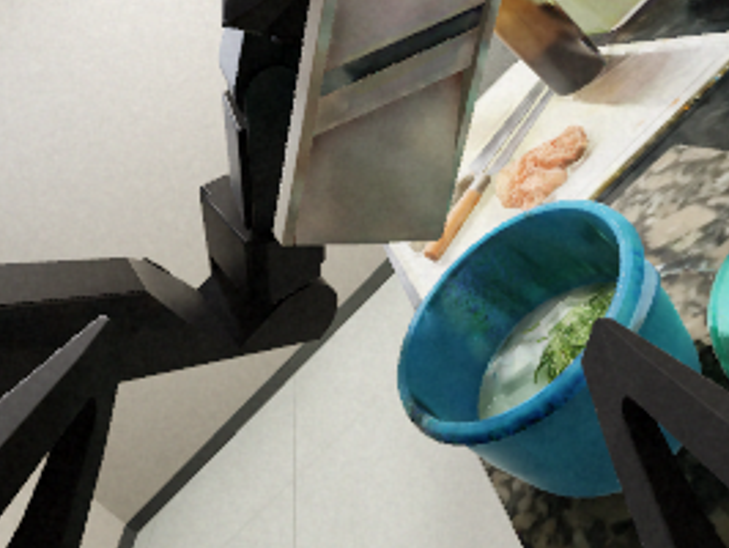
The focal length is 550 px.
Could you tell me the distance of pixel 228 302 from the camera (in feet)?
1.778

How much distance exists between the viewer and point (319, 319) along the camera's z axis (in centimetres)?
58.5

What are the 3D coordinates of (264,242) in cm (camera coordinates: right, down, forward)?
(-8.6, -3.1, 45.8)

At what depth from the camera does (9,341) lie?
0.350 meters

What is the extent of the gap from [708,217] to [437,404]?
229mm

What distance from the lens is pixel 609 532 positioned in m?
0.339

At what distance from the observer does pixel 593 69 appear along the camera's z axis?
2.340ft

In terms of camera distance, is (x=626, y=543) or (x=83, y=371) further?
(x=626, y=543)

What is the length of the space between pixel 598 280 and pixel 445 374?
0.396 feet

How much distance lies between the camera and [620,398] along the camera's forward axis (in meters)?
0.120

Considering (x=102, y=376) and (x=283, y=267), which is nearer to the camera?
(x=102, y=376)

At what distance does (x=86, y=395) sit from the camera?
10.3 centimetres

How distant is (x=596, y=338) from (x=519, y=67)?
3.178 feet

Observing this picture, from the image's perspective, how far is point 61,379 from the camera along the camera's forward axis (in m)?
0.092

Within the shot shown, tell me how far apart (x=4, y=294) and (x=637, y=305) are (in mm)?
369

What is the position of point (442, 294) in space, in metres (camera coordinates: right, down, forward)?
(0.052, 0.007, 0.429)

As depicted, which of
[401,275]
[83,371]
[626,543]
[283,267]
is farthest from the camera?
[401,275]
